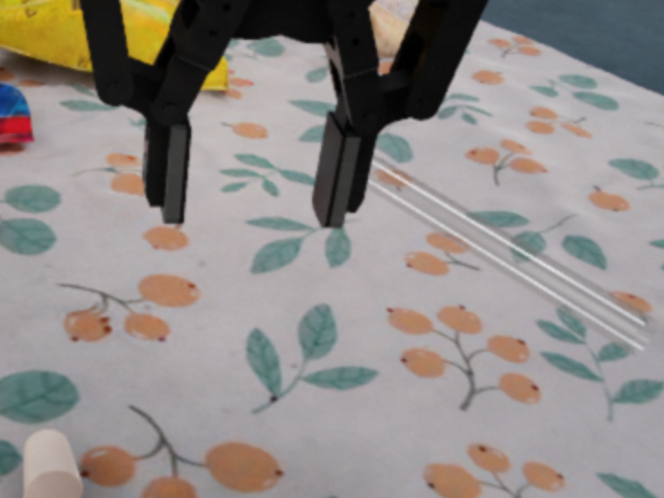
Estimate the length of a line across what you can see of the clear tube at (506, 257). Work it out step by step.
Real size ≈ 2.0 cm
Opposite edges: (498, 270), (519, 238)
Size in pixels = √((519 - 498)² + (270 - 238)²) = 38 px
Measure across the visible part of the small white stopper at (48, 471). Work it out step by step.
Real size ≈ 1.9 cm
Opposite edges: (23, 471), (77, 471)
Size in pixels = 77 - 23 = 54 px
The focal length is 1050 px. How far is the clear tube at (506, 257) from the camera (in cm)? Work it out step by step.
Depth = focal length · real size / size in pixels = 1050 · 2.0 / 38 = 55.3 cm
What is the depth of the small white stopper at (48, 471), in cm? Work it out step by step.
Depth = focal length · real size / size in pixels = 1050 · 1.9 / 54 = 36.9 cm
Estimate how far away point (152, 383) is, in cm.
43.7
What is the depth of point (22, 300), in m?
0.479
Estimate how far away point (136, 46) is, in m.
0.701
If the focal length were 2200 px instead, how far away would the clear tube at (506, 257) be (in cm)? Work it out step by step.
Depth = focal length · real size / size in pixels = 2200 · 2.0 / 38 = 115.8 cm
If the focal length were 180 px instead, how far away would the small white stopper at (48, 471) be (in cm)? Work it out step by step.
Depth = focal length · real size / size in pixels = 180 · 1.9 / 54 = 6.3 cm
